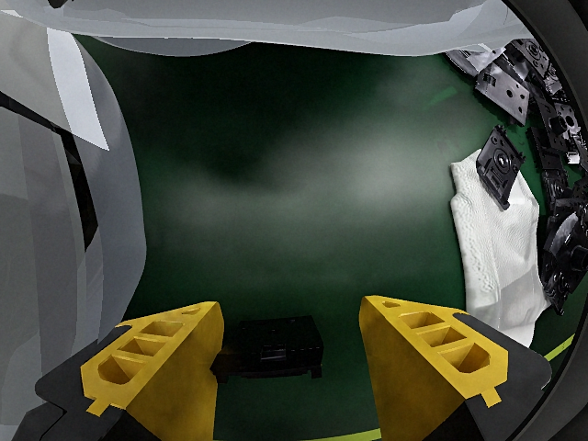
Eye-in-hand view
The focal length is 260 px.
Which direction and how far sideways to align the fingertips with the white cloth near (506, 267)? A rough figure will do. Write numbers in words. Right: fourteen centimetres.
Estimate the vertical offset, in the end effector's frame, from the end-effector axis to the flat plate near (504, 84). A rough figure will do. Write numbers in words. Up: eleven centimetres.
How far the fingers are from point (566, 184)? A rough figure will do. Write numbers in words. Twenty-seven centimetres.
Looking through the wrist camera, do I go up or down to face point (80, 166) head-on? Up.
